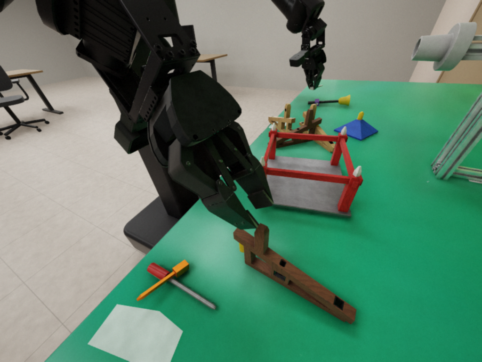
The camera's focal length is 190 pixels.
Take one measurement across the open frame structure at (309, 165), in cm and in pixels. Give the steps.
Actual size: about 16.4 cm
Edge pixels: (260, 158), (361, 174)
Apparent size = sqrt((361 - 260)^2 + (174 - 158)^2) = 102 px
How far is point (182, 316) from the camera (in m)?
0.247
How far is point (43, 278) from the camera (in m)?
1.137
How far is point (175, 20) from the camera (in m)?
0.154
